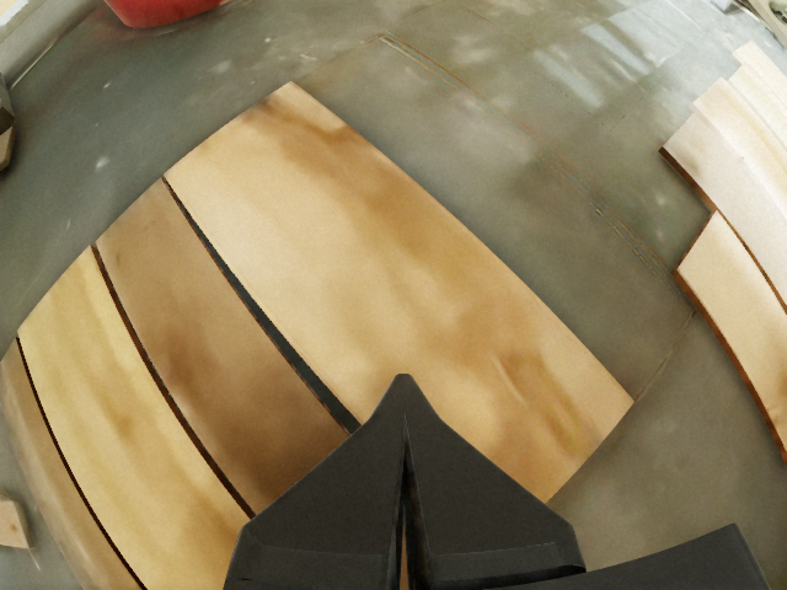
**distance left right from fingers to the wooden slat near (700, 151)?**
Right 16.9 cm.

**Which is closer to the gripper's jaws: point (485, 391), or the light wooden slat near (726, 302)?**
Point (485, 391).

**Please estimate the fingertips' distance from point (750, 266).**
19.2 cm.

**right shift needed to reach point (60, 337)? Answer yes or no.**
No.

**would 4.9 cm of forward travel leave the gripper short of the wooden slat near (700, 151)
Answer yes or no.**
Yes.

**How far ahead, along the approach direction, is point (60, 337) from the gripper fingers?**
2.5 cm.

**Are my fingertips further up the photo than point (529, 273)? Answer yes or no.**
No.

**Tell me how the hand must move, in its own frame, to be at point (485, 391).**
Right 3.0 cm, down 1.4 cm, forward 1.4 cm.

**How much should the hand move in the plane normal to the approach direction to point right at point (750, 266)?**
Right 18.5 cm, up 2.7 cm.

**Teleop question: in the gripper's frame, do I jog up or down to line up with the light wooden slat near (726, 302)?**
Up.

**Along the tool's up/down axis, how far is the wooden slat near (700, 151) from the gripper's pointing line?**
Up 7.8 cm.

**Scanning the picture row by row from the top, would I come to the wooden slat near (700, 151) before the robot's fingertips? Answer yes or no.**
Yes.

